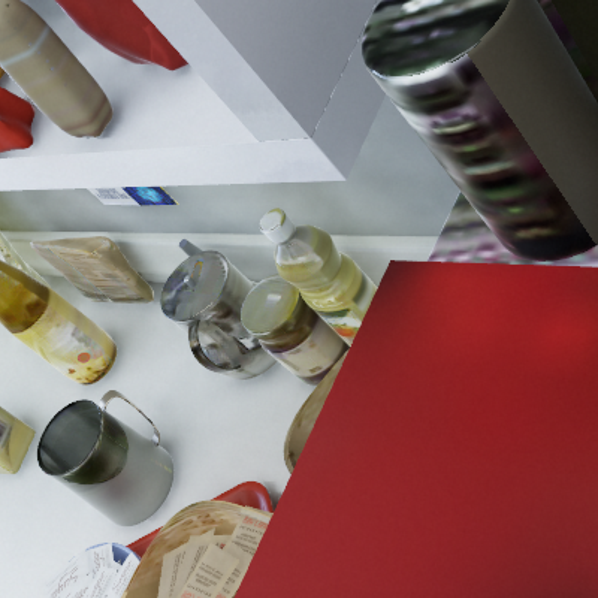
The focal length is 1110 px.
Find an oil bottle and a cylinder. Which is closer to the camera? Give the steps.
Oil bottle: pixel (350, 289), depth ~ 110.1 cm
Cylinder: pixel (571, 169), depth ~ 43.6 cm
Comparison: 43.6 < 110.1
Closer: cylinder
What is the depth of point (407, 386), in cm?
42.3
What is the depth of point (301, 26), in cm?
61.4
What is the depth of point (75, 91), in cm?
73.6
